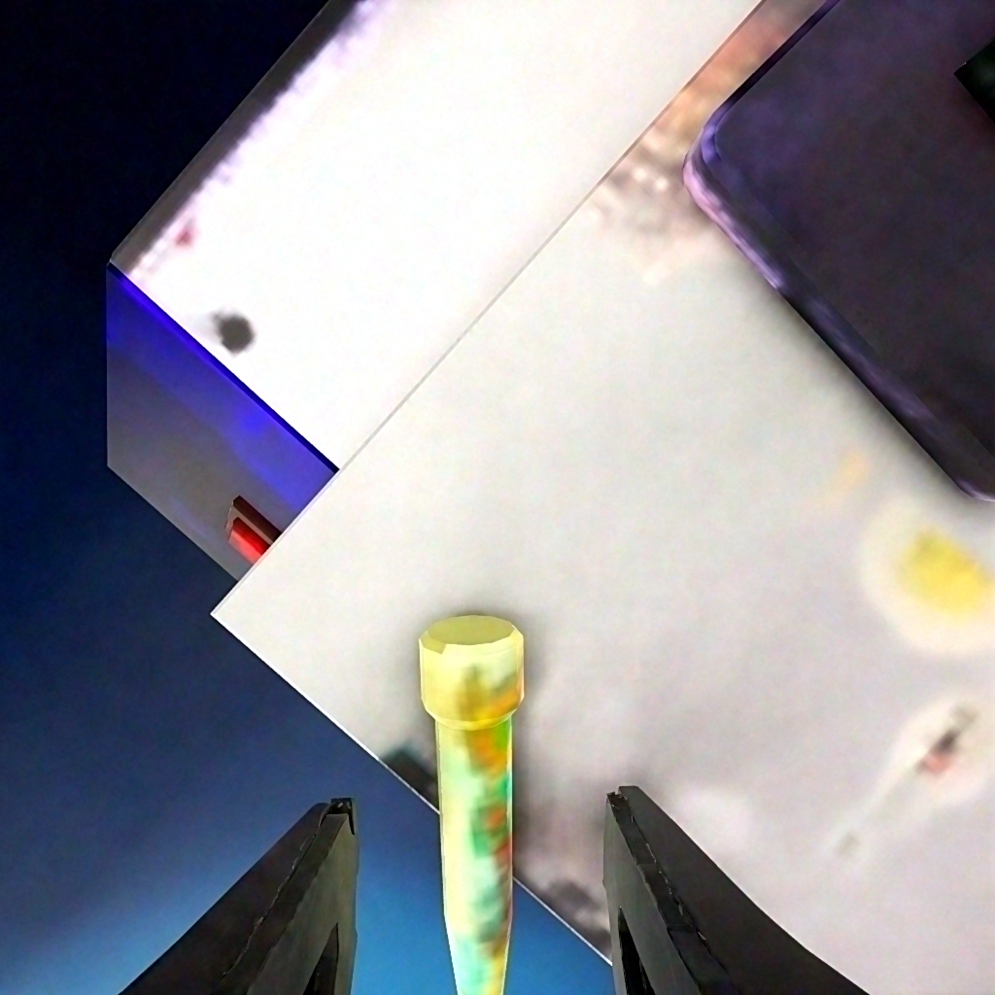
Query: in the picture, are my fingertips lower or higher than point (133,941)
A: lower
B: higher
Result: B
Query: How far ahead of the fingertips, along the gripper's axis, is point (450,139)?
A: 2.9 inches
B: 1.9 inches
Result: A
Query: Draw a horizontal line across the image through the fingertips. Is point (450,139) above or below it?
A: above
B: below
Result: A
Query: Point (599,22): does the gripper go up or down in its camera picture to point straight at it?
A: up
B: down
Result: A
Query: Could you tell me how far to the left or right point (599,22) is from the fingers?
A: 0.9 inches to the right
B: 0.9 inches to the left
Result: A
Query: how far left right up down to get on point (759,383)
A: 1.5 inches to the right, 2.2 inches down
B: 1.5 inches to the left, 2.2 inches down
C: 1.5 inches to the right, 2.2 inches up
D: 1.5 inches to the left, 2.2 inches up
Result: C
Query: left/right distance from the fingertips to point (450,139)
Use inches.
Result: 0.2 inches to the left.
